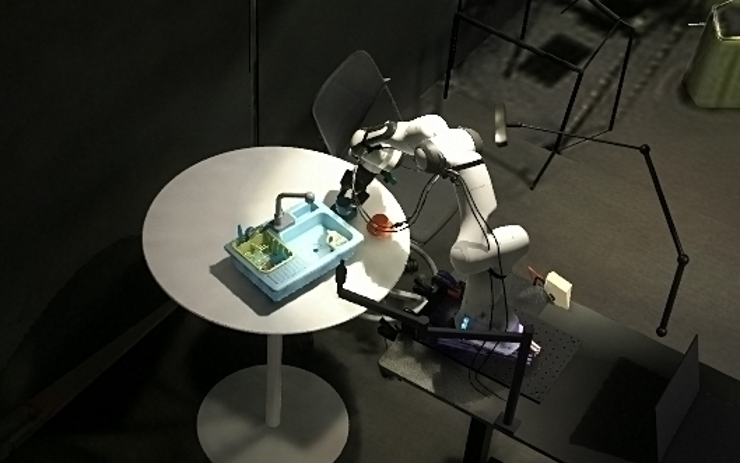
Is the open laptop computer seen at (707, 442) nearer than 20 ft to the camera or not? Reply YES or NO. YES
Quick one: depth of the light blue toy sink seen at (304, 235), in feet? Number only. 14.7
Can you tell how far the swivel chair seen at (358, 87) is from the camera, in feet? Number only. 16.7
